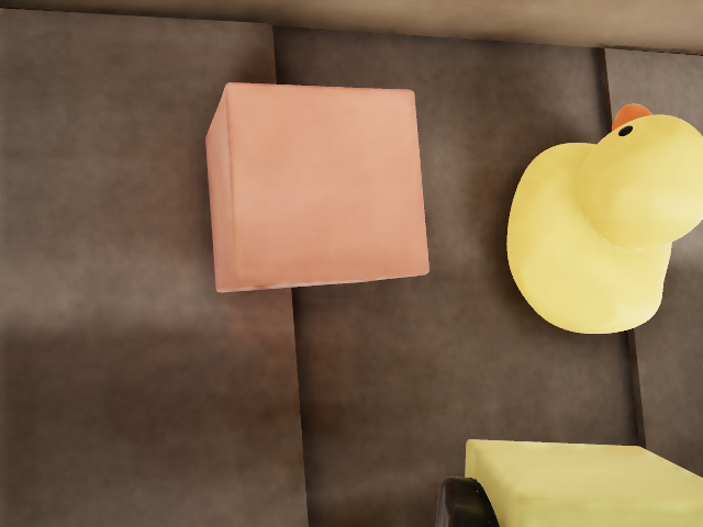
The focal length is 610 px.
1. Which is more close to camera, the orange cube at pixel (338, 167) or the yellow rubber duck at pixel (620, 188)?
orange cube
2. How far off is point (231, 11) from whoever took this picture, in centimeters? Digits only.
14.0
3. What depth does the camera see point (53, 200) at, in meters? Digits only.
0.126
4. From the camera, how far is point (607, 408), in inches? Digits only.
6.7
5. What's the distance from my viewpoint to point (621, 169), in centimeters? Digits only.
12.9
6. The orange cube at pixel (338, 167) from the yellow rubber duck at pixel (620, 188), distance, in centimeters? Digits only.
6.3
